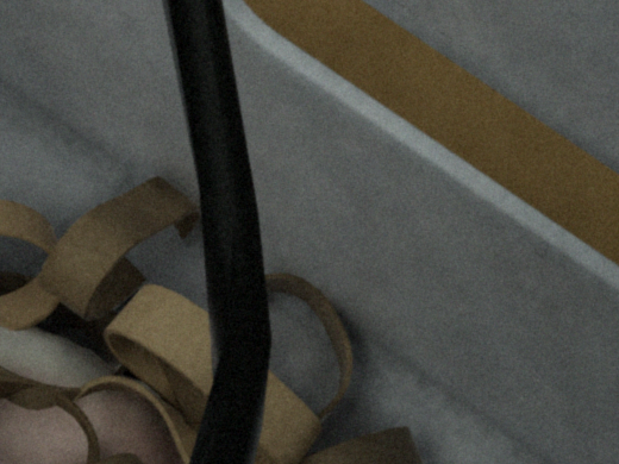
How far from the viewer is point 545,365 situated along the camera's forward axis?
22.0 centimetres

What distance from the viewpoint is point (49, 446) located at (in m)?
0.22

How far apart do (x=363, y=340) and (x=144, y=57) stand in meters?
0.09

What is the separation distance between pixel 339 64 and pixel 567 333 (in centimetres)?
12.0

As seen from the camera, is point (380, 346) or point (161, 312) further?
point (380, 346)

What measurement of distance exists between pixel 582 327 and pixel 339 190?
0.174 ft

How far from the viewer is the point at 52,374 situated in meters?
0.23

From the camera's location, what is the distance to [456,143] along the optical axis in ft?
0.96

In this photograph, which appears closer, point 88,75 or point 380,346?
point 88,75

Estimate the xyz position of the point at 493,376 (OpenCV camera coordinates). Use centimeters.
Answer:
(4.1, 3.2, 23.9)

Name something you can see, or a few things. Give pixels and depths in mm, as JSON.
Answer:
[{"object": "rubber band", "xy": [355, 458], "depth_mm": 222}]

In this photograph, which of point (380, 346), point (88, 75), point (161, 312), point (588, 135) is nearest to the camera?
point (588, 135)

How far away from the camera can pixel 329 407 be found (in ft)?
0.82

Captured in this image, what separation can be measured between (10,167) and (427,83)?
111mm

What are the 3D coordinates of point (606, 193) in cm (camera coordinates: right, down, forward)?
(8.1, -1.1, 29.4)

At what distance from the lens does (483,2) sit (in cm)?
14.5

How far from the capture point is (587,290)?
18.7 centimetres

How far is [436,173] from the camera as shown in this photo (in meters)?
0.19
